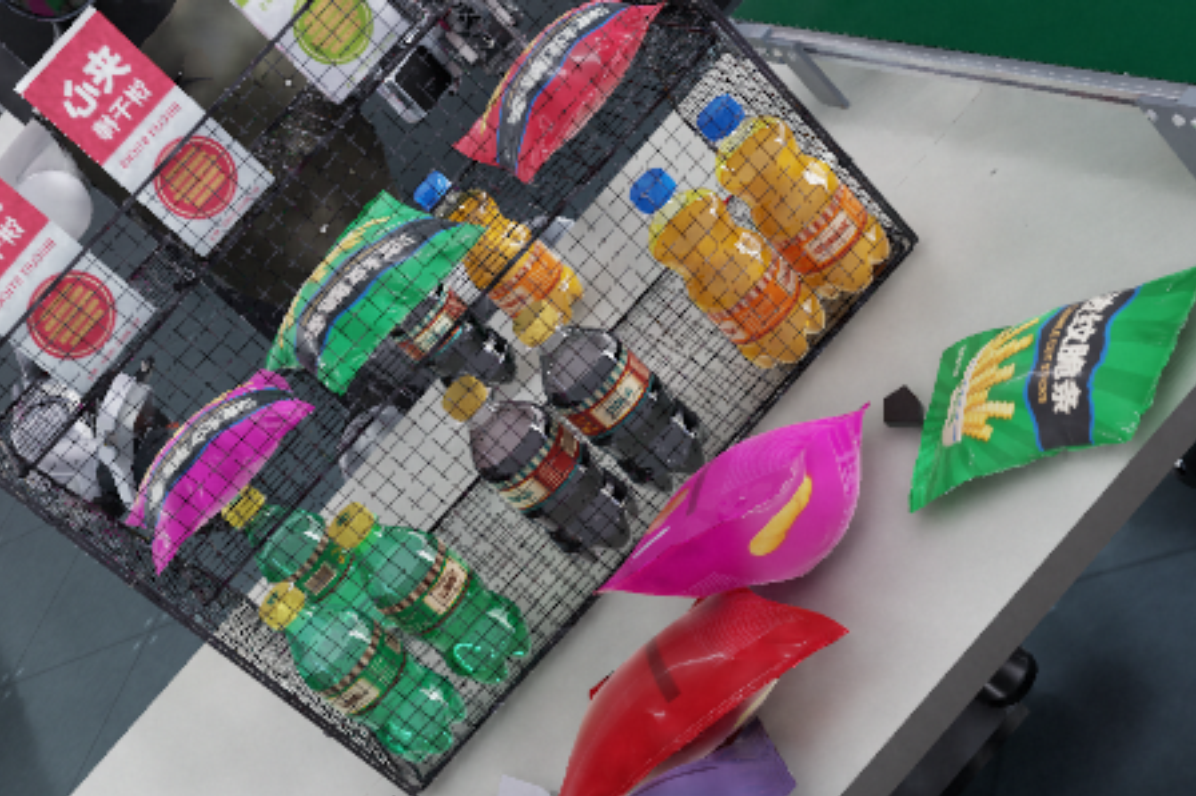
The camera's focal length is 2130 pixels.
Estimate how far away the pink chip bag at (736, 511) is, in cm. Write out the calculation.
Actual span ≈ 7.9 cm
Edges: (720, 454), (758, 584)
Apparent span = √((758 − 720)² + (584 − 454)²) = 135 px
Depth = focal length × actual span / apparent span = 2130 × 7.9 / 135 = 124.6 cm
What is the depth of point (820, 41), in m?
1.545
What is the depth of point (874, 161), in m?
1.529
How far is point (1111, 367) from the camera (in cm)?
115.3
